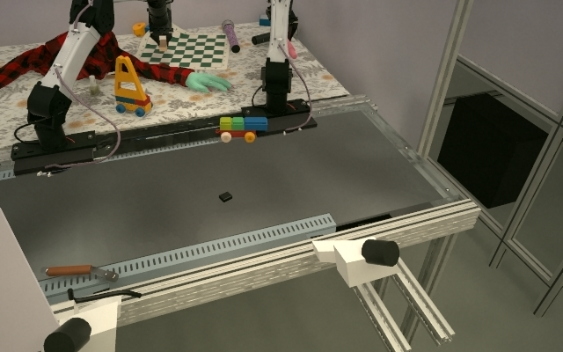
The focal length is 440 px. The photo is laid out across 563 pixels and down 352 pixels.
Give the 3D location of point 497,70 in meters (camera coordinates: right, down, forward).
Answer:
(0.815, -0.397, 1.672)

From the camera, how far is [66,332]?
576 millimetres

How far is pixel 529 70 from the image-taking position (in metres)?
1.542

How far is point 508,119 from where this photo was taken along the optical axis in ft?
6.831

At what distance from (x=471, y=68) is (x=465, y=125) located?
1.620 ft

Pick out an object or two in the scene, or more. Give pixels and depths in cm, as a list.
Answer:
- colourful toy block vehicle [129, 100]: 129.7 cm
- purple glitter microphone [233, 43]: 167.8 cm
- toy cart [251, 123]: 119.1 cm

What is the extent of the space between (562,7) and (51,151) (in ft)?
5.099

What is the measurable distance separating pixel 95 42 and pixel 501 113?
1821 mm

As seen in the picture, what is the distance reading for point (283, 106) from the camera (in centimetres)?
128.8

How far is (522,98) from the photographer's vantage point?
1571mm

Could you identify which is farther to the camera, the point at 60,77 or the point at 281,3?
the point at 281,3

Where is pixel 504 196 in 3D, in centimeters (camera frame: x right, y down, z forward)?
(108.6, 10.1, 215.8)

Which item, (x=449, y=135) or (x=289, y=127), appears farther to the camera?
(x=449, y=135)

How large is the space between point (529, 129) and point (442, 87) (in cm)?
112.4

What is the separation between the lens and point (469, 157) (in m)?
2.225

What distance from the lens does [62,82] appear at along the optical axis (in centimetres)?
108.0

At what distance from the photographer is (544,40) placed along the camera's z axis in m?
1.463

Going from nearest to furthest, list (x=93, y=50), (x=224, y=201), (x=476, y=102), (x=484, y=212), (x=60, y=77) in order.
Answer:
(x=224, y=201) < (x=60, y=77) < (x=93, y=50) < (x=484, y=212) < (x=476, y=102)
